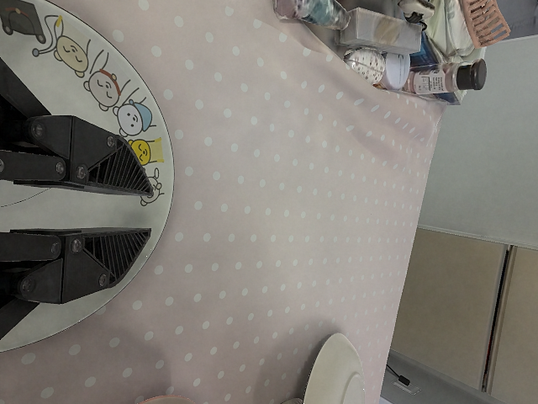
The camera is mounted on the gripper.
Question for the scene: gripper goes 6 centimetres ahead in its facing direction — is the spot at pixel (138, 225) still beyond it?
Yes
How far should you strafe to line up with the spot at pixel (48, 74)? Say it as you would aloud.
Seven centimetres left
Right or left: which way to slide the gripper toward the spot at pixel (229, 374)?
Right
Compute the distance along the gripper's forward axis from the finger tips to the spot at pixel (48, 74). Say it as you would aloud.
Two centimetres
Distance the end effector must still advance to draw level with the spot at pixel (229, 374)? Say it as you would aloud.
Twenty-two centimetres
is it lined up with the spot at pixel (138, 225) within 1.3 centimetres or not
No
